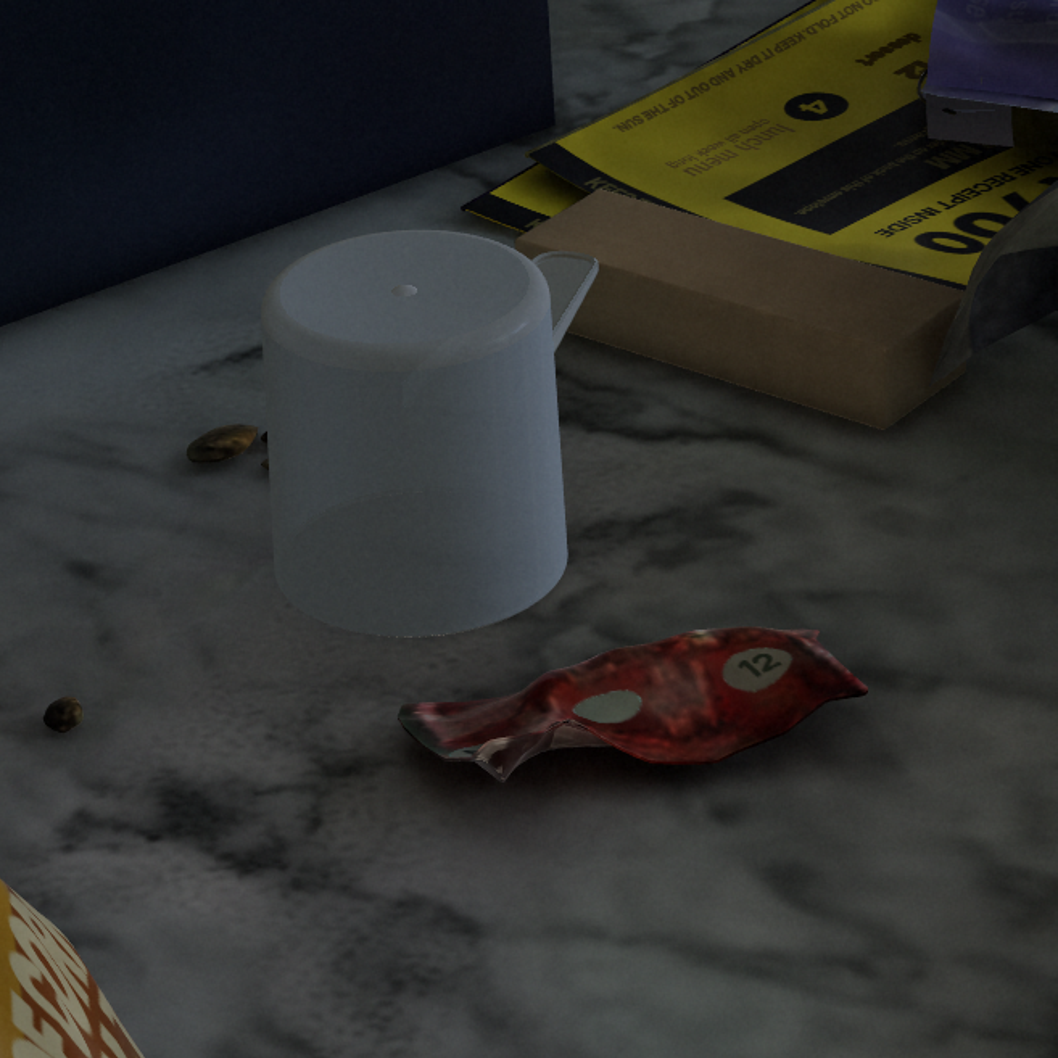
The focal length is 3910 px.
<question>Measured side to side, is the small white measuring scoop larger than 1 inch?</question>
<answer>Yes.</answer>
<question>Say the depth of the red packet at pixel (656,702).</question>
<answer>The red packet at pixel (656,702) sits 21.7 inches from the camera.</answer>
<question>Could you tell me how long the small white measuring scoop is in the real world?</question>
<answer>The overall length of the small white measuring scoop works out to 2.5 inches.</answer>
